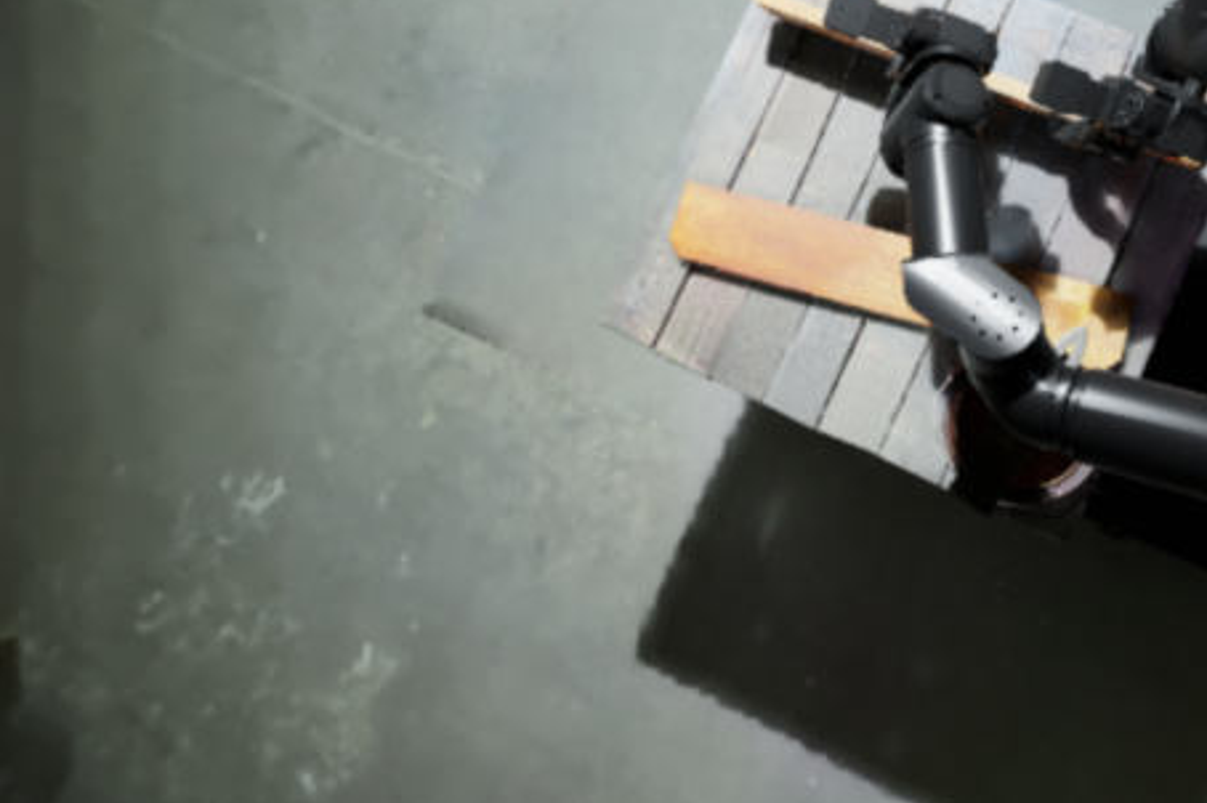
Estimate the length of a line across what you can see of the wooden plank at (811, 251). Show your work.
Physical size: about 9.9 cm
Edge pixels: (801, 292), (821, 215)
Size in pixels = sqrt((821 - 801)^2 + (292 - 215)^2) = 80 px
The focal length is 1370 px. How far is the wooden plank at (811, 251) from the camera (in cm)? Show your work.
Depth = focal length * physical size / size in pixels = 1370 * 9.9 / 80 = 169.5 cm
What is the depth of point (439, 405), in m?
2.62
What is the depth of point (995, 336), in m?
1.17
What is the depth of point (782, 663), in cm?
240.6
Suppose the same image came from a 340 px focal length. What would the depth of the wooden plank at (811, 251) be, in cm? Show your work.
Depth = focal length * physical size / size in pixels = 340 * 9.9 / 80 = 42.1 cm
